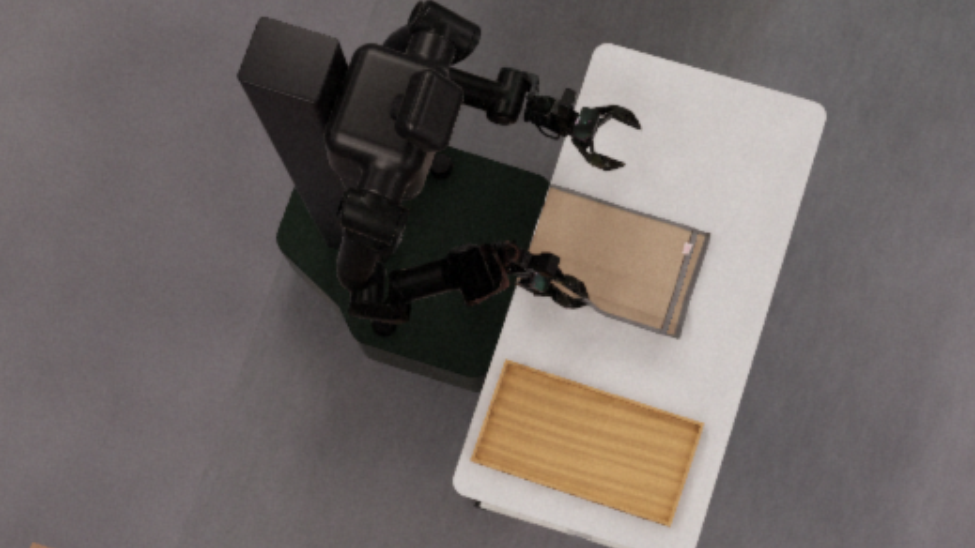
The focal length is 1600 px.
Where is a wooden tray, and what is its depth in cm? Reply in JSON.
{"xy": [577, 447], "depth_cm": 380.9}
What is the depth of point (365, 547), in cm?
458.2
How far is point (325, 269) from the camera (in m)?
4.393
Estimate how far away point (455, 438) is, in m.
4.630
